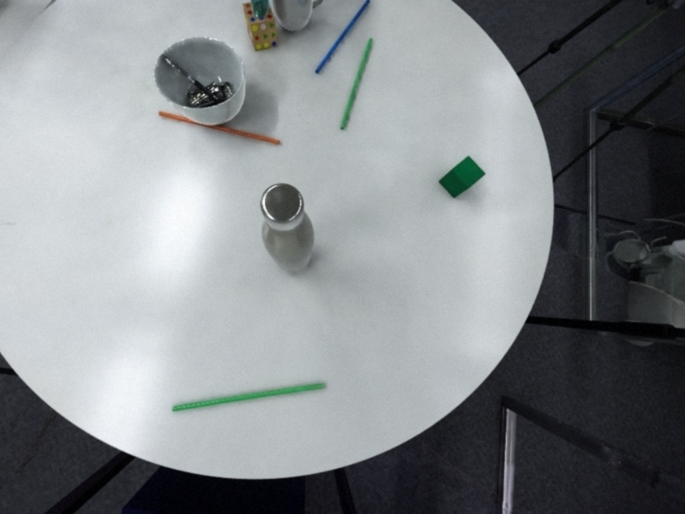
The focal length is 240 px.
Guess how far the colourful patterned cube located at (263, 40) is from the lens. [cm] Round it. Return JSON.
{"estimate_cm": 50}
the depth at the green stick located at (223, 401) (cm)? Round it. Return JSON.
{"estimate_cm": 38}
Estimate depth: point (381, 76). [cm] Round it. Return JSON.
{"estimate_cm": 55}
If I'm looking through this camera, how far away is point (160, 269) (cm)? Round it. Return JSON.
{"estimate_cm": 40}
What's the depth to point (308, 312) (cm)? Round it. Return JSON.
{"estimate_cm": 43}
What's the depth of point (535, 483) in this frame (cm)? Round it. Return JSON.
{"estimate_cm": 117}
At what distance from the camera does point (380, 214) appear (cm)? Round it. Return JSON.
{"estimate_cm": 49}
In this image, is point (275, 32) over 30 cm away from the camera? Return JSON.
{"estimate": true}
